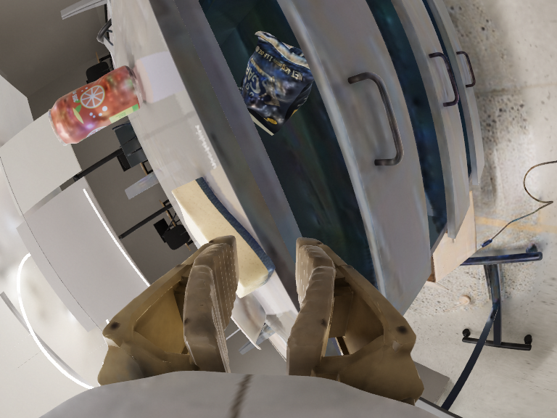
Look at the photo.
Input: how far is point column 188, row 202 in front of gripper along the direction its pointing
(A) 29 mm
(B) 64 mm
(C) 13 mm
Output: B
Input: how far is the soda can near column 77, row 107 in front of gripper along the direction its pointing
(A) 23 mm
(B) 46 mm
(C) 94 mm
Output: C
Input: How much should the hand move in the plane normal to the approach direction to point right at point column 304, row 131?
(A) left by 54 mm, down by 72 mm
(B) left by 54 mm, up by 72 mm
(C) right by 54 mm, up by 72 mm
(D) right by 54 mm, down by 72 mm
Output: C
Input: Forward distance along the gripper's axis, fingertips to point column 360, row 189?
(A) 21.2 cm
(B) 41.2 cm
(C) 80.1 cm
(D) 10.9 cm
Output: D
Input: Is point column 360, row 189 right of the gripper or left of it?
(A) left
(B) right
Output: B
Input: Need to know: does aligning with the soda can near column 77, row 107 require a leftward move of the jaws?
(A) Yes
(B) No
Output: A
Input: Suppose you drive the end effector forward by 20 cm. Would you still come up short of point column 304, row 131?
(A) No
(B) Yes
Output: B
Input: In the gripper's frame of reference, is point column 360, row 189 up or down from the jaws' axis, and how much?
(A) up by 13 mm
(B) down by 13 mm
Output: A
